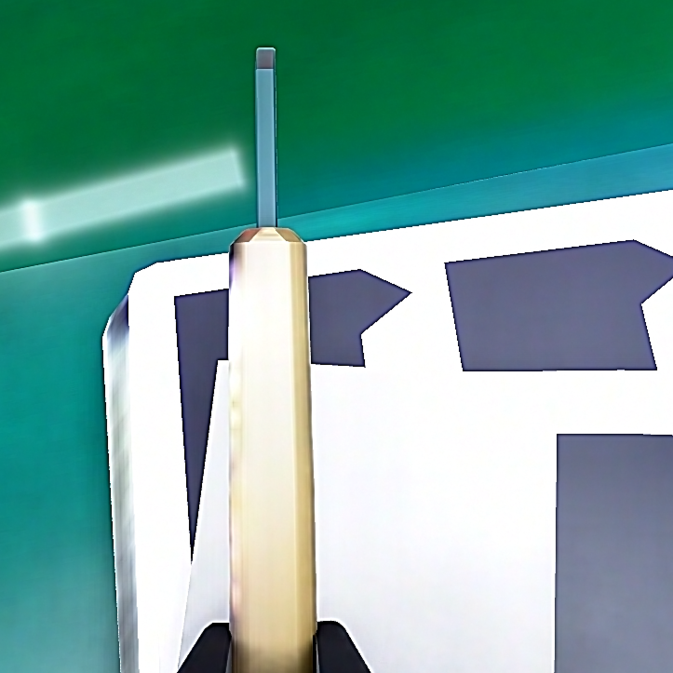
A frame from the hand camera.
Estimate depth: the point at [278, 505]. Measure in centimeters. Leave out the unit. -> 9.6
How far does the camera sit from the point at [318, 158], in centimeters? Leave out the unit. -> 21.9
How far do you reckon the point at [634, 112] is from the point at [334, 644], in centimeters? Leave out the unit. -> 17.2
What distance separates the point at [452, 376] from the camera, in centimeters? Leave out the unit. -> 16.2
Relative to the camera, is the point at [241, 442] nearer than the point at [634, 112]? -> yes
